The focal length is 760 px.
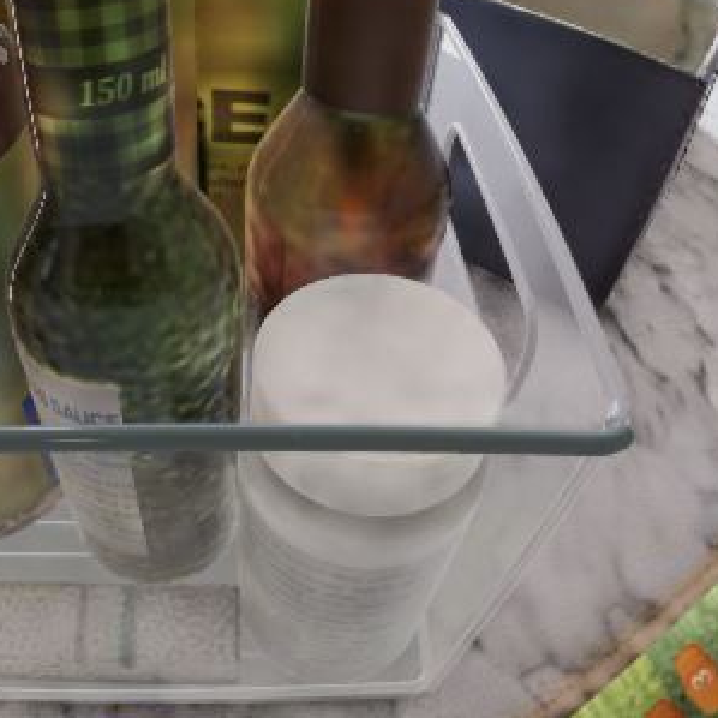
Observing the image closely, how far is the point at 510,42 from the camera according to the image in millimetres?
248

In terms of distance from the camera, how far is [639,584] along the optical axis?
9.07 inches

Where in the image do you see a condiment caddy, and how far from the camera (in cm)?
[140, 567], 12.1 cm

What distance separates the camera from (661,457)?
0.268m

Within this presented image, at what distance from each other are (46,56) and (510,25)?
0.187 metres

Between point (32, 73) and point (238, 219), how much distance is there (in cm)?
11.9

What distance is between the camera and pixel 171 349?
0.135m

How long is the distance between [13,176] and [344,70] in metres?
0.069

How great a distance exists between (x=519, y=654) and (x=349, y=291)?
4.96 inches

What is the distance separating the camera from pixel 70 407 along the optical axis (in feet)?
0.465

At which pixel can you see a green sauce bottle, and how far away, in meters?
[159,289], 0.129 meters

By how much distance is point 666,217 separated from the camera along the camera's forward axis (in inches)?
15.01

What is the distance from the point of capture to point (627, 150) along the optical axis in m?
0.252

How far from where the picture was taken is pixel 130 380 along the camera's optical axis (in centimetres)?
13.6

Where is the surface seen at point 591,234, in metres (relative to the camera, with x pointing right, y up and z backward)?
(0.089, 0.050, -0.282)

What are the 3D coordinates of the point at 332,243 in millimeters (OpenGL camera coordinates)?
(-5, 24, -159)
